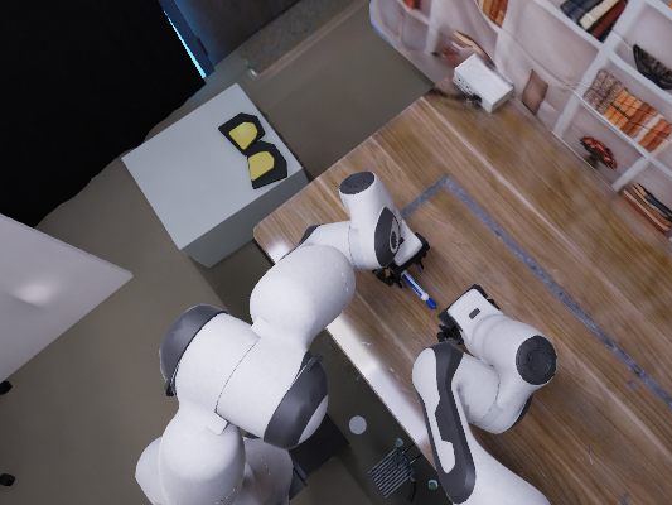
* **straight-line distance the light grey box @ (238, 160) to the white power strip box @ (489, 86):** 106cm.
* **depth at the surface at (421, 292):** 121cm.
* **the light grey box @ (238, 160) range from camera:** 203cm.
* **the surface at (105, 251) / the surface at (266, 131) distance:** 94cm.
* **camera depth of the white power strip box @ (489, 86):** 129cm.
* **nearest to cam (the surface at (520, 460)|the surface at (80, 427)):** The surface at (520, 460).
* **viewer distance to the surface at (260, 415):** 59cm.
